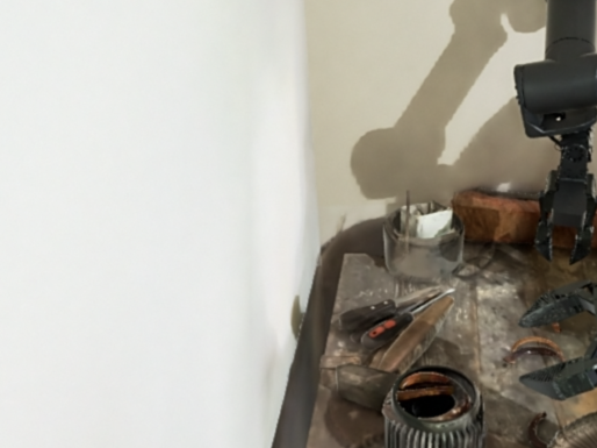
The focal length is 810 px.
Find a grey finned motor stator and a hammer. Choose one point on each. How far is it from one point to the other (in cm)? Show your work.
Grey finned motor stator: at (423, 447), depth ≈ 105.9 cm
Hammer: at (357, 385), depth ≈ 123.6 cm
Gap in the image plane ≈ 10.2 cm
Depth gap = 123.6 - 105.9 = 17.7 cm
Straight-line distance = √(gap in the image plane² + depth gap²) = √(10.2² + 17.7²) = 20.4 cm
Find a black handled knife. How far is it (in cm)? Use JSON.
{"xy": [368, 314], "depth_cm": 140.5}
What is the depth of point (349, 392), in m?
1.252
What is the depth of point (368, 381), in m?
1.240
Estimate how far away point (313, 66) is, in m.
1.569
